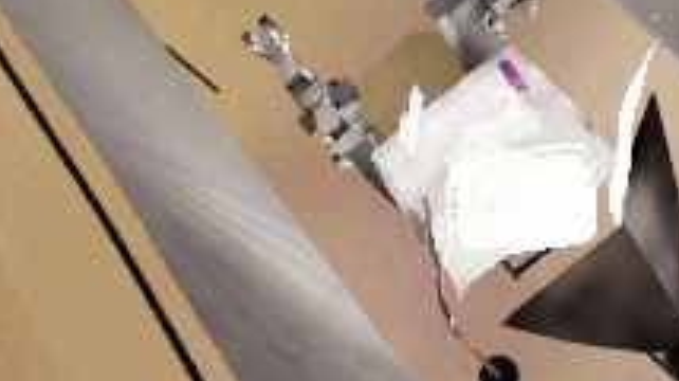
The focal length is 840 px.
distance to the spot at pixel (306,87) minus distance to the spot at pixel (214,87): -157 cm
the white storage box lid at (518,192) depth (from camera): 229 cm
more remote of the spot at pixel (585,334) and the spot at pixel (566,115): the spot at pixel (566,115)
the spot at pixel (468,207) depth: 232 cm
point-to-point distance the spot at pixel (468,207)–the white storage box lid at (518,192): 14 cm
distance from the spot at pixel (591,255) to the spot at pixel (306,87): 85 cm
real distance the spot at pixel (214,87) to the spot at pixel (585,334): 217 cm
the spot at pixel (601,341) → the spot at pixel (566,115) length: 66 cm
